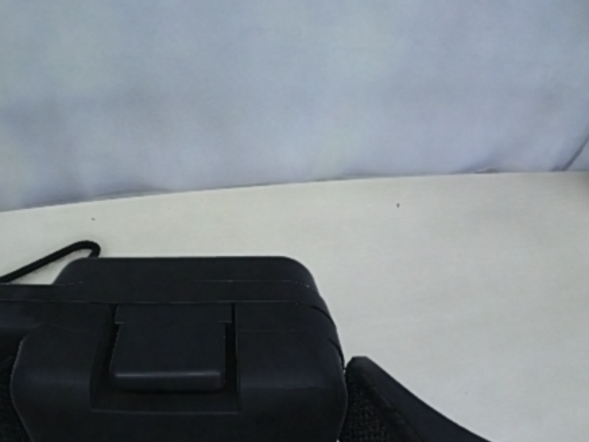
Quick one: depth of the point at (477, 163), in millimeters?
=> 482 mm
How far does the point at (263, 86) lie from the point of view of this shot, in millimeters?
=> 338 mm
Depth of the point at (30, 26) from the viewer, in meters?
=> 0.246 m
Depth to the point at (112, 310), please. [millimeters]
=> 108 mm
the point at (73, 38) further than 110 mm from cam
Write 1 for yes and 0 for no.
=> 1
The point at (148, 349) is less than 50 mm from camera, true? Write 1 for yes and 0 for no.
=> 0
